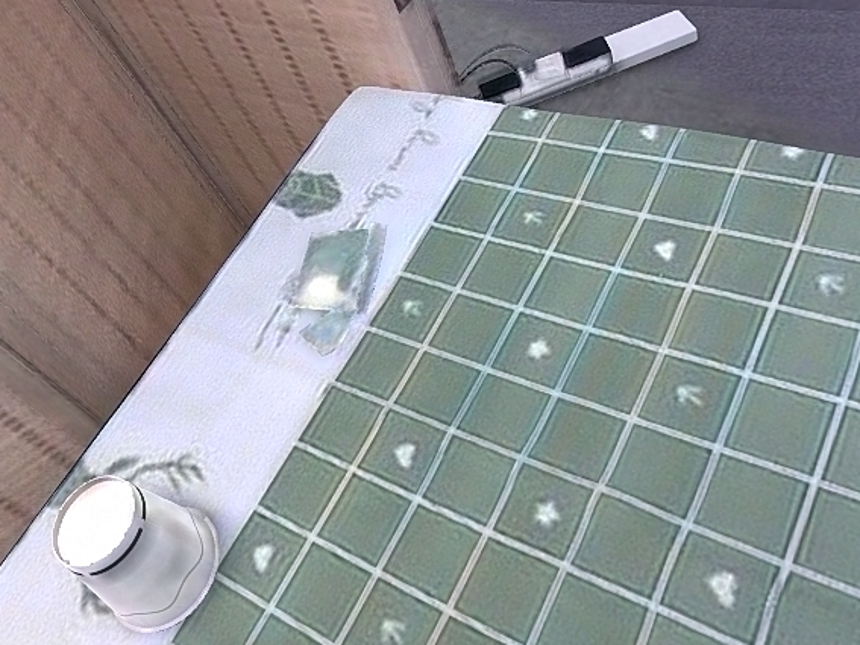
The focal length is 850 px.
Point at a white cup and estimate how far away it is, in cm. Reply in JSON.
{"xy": [147, 533], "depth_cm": 49.1}
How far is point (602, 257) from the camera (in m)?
0.58
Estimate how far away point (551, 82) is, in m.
1.78
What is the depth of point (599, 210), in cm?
60.9
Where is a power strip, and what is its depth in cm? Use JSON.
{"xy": [619, 44], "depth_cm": 178.6}
